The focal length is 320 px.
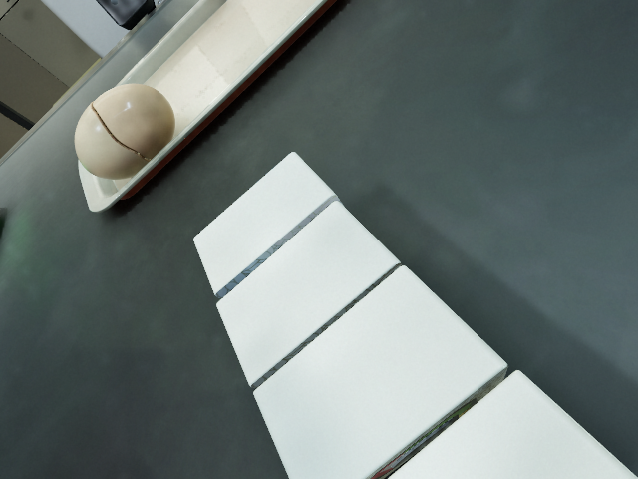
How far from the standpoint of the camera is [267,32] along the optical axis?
0.200 metres

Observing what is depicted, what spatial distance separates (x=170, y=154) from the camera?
18.0 cm

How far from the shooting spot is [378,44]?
0.497 ft

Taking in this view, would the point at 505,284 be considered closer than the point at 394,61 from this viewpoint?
Yes

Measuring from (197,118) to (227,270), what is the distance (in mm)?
128

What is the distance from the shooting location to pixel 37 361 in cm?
15.7

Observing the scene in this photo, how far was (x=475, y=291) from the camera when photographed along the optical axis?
88mm

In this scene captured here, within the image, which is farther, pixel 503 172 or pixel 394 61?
pixel 394 61

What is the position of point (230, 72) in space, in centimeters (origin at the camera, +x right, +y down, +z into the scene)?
(-5.7, -10.6, 19.9)

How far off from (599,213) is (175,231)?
158 mm

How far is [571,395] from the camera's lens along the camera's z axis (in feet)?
0.234

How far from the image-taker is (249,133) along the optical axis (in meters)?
0.165

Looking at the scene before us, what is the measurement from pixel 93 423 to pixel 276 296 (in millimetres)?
117

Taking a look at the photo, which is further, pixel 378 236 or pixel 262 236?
pixel 378 236

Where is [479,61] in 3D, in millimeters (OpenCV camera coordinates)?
(58, -65, 122)

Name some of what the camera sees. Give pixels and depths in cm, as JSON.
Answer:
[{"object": "egg", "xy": [131, 106], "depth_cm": 15.5}]

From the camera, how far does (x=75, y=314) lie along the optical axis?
160 mm

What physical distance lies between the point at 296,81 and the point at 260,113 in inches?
0.98
